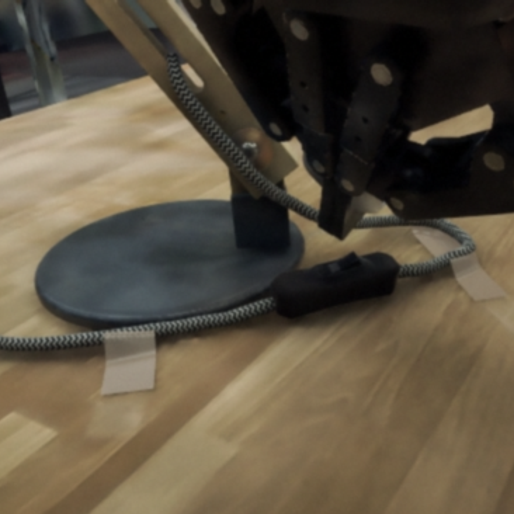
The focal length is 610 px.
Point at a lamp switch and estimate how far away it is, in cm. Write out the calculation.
Location: (378, 281)
Edges: (272, 297), (400, 266)
Apparent span = √((400 - 272)² + (297 - 266)²) = 132 px
Physical span ≈ 6.2 cm
Depth = focal length × physical span / apparent span = 610 × 6.2 / 132 = 28.7 cm
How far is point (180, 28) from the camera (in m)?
0.265
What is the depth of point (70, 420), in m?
0.235
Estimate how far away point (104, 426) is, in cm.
23.0
